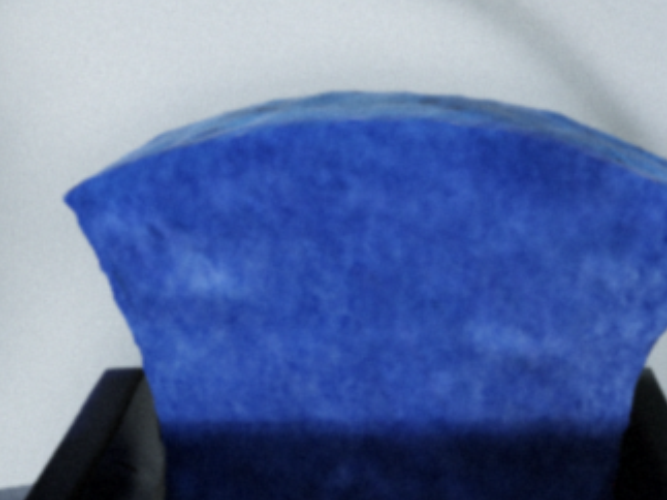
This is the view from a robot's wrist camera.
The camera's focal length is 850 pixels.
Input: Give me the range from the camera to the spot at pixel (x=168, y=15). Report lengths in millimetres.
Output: 123
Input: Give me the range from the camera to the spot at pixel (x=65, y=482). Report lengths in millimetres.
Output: 116
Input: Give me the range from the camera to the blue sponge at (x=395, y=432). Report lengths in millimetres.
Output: 123
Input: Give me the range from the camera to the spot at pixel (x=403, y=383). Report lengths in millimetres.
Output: 119
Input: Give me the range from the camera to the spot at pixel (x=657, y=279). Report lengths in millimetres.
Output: 106
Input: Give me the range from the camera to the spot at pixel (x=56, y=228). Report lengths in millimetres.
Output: 139
